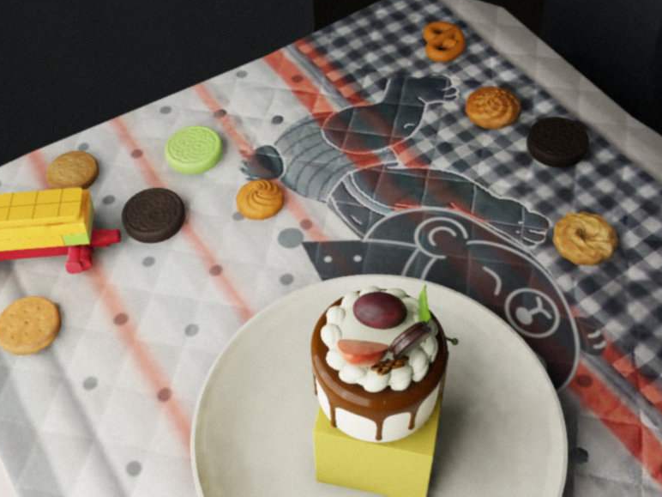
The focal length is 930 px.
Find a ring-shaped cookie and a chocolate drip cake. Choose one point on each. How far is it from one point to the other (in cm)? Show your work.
Ring-shaped cookie: pixel (595, 234), depth ≈ 58.5 cm
Chocolate drip cake: pixel (375, 352), depth ≈ 40.4 cm
Offset across the image ≈ 16.0 cm
Depth offset = 58.5 - 40.4 = 18.1 cm
Straight-line distance = √(offset across the image² + depth offset²) = √(16.0² + 18.1²) = 24.2 cm
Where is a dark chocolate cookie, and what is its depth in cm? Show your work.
Position in the image: (147, 219)
Opposite edges: (122, 223), (185, 207)
Apparent span = √((185 - 122)² + (223 - 207)²) = 65 px
Actual span ≈ 4.3 cm
Distance = focal length · actual span / apparent span = 930 · 4.3 / 65 = 61.5 cm
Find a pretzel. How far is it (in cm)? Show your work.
Position in the image: (454, 49)
Opposite edges: (428, 42), (465, 42)
Apparent span = 465 - 428 = 37 px
Actual span ≈ 2.9 cm
Distance = focal length · actual span / apparent span = 930 · 2.9 / 37 = 72.9 cm
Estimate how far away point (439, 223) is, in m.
0.61
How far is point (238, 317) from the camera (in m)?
0.57
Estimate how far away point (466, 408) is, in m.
0.52
